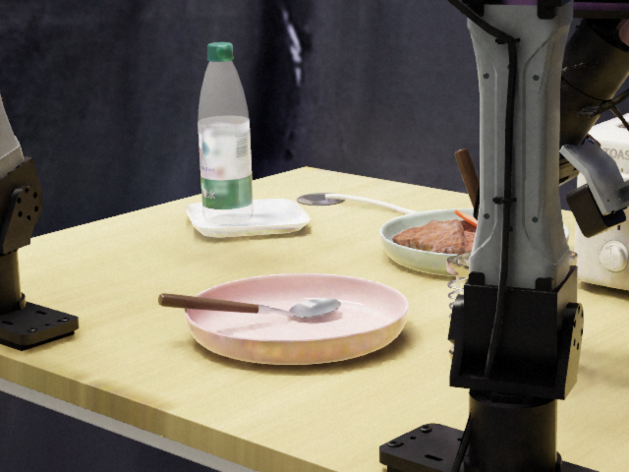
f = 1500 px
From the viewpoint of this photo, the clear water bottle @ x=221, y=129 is 179 cm away.
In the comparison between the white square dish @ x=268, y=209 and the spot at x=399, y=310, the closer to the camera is the spot at x=399, y=310.
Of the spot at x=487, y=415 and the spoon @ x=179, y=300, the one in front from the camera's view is the spot at x=487, y=415.
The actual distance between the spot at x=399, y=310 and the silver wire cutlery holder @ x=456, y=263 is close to 13 cm.
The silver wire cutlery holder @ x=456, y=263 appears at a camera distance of 132 cm.
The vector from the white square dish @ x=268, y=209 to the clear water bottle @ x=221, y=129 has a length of 15 cm.
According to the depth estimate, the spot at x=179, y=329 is 145 cm from the camera.
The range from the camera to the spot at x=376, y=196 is 197 cm.
